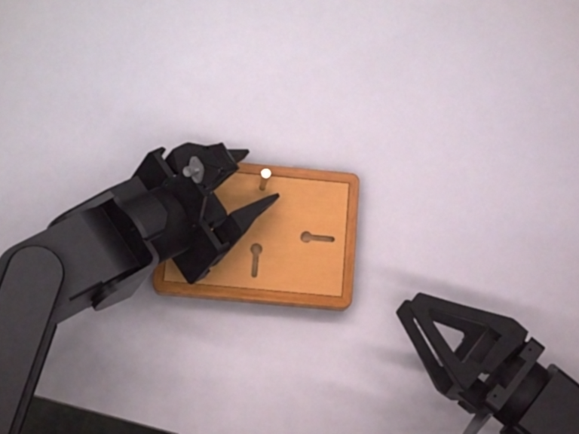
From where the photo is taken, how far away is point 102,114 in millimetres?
1148

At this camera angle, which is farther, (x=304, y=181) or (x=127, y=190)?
(x=304, y=181)

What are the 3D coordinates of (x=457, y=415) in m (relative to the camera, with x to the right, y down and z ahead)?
(0.145, 0.172, 1.107)

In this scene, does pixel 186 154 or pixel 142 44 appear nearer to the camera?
pixel 186 154

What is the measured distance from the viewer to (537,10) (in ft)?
3.971

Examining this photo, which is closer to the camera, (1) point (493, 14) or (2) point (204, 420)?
(2) point (204, 420)

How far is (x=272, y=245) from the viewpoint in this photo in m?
1.109

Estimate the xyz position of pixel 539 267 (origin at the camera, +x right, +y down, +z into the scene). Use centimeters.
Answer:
(22.4, 4.6, 114.7)

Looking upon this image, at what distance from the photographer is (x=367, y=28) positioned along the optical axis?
119.1 centimetres

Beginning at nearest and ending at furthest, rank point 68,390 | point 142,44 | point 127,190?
point 127,190
point 68,390
point 142,44

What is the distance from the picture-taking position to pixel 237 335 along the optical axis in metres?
1.108

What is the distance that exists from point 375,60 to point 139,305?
1.028 feet

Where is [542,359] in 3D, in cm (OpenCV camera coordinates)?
(22.2, 12.5, 112.6)

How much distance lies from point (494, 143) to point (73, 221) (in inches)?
16.16

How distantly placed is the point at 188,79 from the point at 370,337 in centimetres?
28.5

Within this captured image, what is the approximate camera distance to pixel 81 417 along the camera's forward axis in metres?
1.797

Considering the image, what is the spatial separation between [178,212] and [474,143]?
306mm

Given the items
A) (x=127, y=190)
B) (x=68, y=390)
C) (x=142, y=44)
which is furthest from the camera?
(x=142, y=44)

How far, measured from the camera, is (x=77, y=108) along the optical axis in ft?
3.764

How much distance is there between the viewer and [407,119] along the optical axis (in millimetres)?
1172

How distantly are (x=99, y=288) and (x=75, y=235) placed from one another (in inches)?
1.73

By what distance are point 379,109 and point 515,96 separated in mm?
128

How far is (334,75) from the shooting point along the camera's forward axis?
1.176 m
